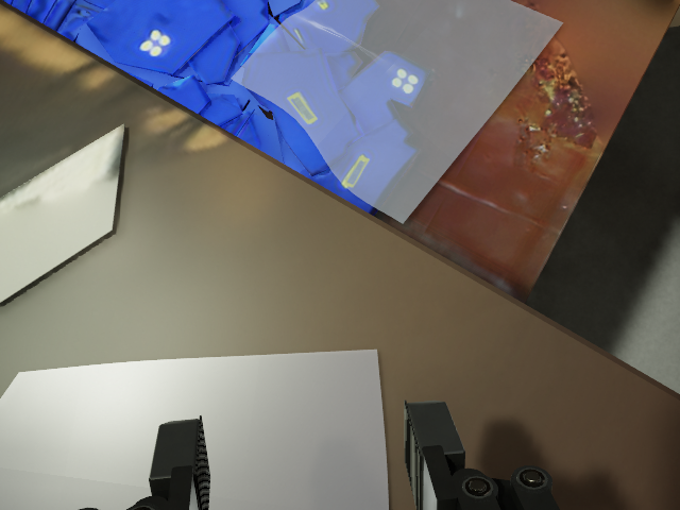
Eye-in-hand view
Prompt: Is pixel x=642, y=181 or the flat white pointed strip seen at x=87, y=191 the nearer one?
Response: flat white pointed strip seen at x=87, y=191

Prompt: Is pixel x=18, y=215 or the thin translucent sheet seen at x=407, y=61 the nearer one?
Response: pixel x=18, y=215

Prompt: Is pixel x=253, y=111 or pixel x=414, y=493 the nearer one?
Response: pixel x=414, y=493

